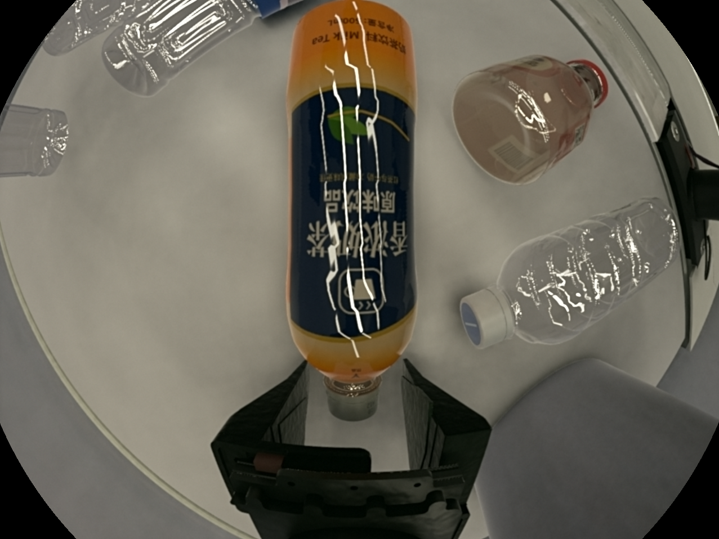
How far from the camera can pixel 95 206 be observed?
0.148 m

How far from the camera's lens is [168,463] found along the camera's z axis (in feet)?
0.647

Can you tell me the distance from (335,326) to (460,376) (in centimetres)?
12.8

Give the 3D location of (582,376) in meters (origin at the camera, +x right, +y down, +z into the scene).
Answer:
(0.184, 0.089, 0.156)

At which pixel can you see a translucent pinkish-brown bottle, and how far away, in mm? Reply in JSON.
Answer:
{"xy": [519, 143], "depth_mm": 105}

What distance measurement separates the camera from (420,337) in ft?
0.567

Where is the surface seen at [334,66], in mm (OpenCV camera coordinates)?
(-10, -80, 84)

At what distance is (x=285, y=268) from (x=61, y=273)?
265 millimetres

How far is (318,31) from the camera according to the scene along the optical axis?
8.3 cm

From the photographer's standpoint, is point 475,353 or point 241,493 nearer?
point 241,493

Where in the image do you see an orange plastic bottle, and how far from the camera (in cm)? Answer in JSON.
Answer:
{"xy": [362, 124], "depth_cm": 9.1}

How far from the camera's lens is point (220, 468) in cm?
7.7

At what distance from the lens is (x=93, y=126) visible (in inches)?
5.28

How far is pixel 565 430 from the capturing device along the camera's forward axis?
0.124 metres

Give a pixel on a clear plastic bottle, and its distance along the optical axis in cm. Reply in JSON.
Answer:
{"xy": [585, 264], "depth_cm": 10.6}

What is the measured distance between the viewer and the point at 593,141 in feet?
0.492

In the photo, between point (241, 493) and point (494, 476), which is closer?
point (241, 493)

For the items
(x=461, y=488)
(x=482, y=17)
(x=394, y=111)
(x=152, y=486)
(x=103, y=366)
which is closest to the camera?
(x=461, y=488)

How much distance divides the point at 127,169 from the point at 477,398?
1.091 feet

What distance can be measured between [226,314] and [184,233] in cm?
6.3
